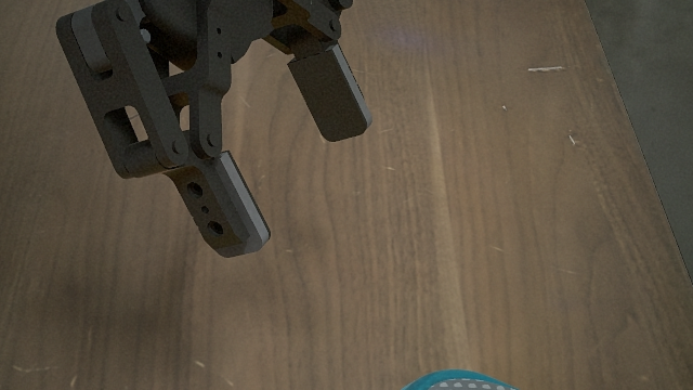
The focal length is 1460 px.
Need depth of the point at [650, 40] from the camera.
1) 1.455 m 2) 0.917 m
1)
How much further from the lens than the point at [191, 83] is the point at [328, 385]?
1) 0.106 m 2) 0.061 m 3) 0.185 m
1)
what is distance of the point at [473, 294] to the camera
1) 2.508 m 2) 0.671 m 3) 1.298 m 4) 0.347 m
2)
For this image, determine the depth of the point at [338, 338].
1) 0.641 m 2) 1.047 m
1)
From the viewpoint of this shot, is the point at [570, 165] under 0.5 m away?
1) No 2) Yes
1)
Given 0.4 m, is the point at [289, 222] nearer the camera than that?
1) Yes 2) No
2)
Using depth, how far is the point at [191, 83] from the point at [473, 294]?
1) 0.216 m 2) 0.106 m 3) 0.903 m 4) 0.441 m
1)
What is the Euclidean distance between the point at [338, 338] and the point at [650, 40]?
1) 1.602 m 2) 0.896 m
2)
